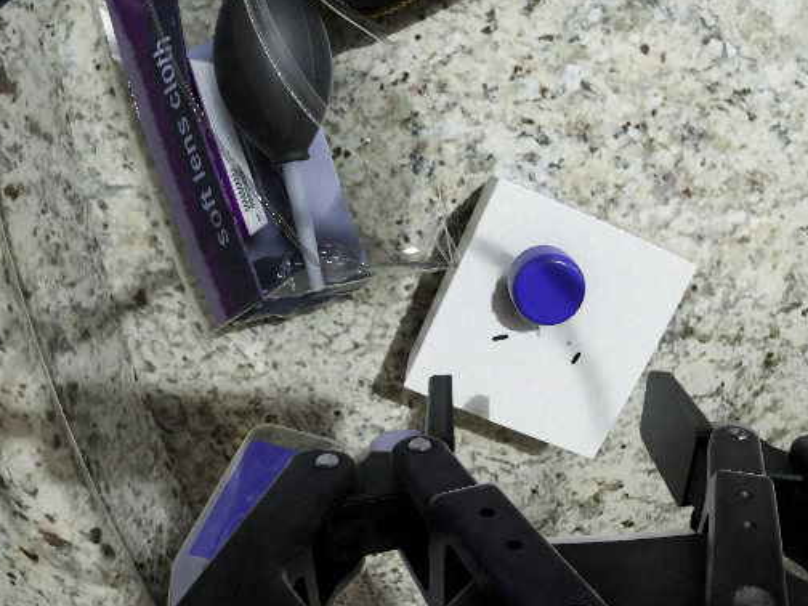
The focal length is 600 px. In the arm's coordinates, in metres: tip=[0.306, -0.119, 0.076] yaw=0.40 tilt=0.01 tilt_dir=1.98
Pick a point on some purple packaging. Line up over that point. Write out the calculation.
Purple packaging: at (169, 8)
Where the gripper would land: (514, 305)
Gap right in the image ≈ -0.135 m
Gap up in the image ≈ 0.127 m
Image right, in the arm's axes = (cos(yaw), sin(yaw)) = (cos(0.40), sin(0.40)) = (0.921, 0.389)
Image up, in the arm's axes = (-sin(yaw), cos(yaw)) = (-0.389, 0.921)
Move = gap right * image right + gap up * image up = -0.135 * (0.921, 0.389) + 0.127 * (-0.389, 0.921) = (-0.174, 0.064) m
Target = tip + move = (0.306, -0.119) + (-0.174, 0.064) = (0.132, -0.055) m
Distance to move = sqrt((-0.174)^2 + 0.064^2) = 0.185 m
Lined up before the move (within 0.02 m)? 0.185 >= 0.02, so no
